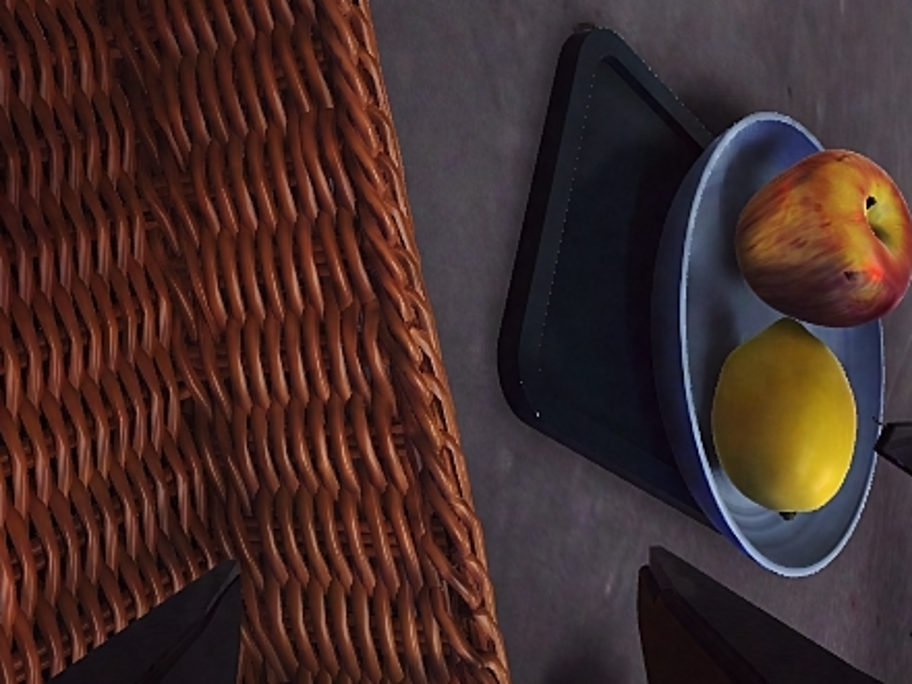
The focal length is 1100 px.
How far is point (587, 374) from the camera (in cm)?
41.2
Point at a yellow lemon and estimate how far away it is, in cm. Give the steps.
Position in the image: (794, 440)
Edges: (735, 348), (833, 495)
Span in the image = sqrt((833 - 735)**2 + (495 - 348)**2) = 177 px
True span ~ 6.8 cm
Depth = focal length * true span / span in the image = 1100 * 6.8 / 177 = 42.3 cm
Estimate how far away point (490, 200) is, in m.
0.387
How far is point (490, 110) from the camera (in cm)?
39.1
